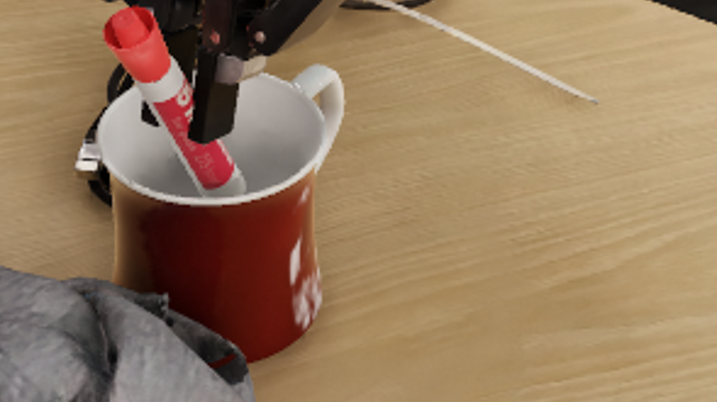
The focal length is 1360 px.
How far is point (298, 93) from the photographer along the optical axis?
0.579 meters

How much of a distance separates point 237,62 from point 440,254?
0.602 feet

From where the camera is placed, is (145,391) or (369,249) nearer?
(145,391)

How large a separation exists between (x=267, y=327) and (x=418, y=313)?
7.5 cm

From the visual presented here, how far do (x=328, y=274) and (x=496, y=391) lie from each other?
101 mm

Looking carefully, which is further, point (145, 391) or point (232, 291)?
point (232, 291)

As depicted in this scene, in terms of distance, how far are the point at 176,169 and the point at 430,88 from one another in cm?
19.0

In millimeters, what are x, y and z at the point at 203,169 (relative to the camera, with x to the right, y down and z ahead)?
(-61, -13, 537)

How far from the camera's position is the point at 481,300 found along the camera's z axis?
61.8cm

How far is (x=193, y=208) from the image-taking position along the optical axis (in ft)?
1.715

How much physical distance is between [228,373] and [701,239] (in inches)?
10.07

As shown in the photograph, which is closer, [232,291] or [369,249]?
[232,291]

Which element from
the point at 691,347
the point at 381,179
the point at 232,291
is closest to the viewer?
the point at 232,291

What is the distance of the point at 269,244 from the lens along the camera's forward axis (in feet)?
1.803

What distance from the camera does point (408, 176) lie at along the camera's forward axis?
0.687m

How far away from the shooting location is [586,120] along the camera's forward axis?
732 millimetres

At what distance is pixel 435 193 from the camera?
2.222 ft

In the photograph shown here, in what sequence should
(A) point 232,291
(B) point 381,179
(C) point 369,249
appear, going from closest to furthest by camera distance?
1. (A) point 232,291
2. (C) point 369,249
3. (B) point 381,179

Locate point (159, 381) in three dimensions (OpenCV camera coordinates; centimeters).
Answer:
(-7.0, 6.3, 48.3)

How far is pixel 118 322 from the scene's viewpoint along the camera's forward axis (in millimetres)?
503

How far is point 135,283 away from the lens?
56.8 cm

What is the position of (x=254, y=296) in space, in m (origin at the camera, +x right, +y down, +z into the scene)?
(-0.042, 0.039, 0.562)
